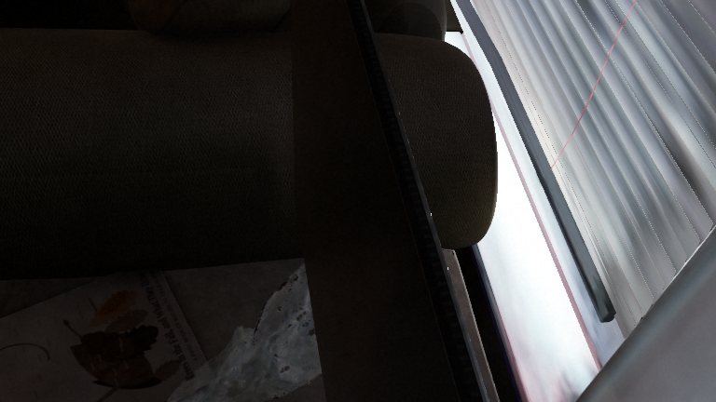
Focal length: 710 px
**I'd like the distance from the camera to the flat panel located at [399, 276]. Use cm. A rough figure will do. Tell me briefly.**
The distance from the camera to the flat panel located at [399, 276] is 22 centimetres.

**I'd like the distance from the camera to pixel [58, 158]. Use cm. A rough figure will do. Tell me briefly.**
The distance from the camera to pixel [58, 158] is 61 centimetres.

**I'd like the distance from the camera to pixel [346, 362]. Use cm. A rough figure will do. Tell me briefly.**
The distance from the camera to pixel [346, 362] is 37 centimetres.

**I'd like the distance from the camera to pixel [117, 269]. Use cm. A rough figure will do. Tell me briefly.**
The distance from the camera to pixel [117, 269] is 68 centimetres.

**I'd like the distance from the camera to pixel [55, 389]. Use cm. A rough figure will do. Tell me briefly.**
The distance from the camera to pixel [55, 389] is 60 centimetres.

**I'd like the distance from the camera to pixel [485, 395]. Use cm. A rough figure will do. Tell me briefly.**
The distance from the camera to pixel [485, 395] is 16 centimetres.

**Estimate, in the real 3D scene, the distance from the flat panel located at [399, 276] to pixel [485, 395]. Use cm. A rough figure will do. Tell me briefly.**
The real-world distance between the flat panel located at [399, 276] and pixel [485, 395] is approximately 6 centimetres.

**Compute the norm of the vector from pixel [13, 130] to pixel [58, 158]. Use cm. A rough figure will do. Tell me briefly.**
The direct distance between pixel [13, 130] and pixel [58, 158] works out to 4 centimetres.

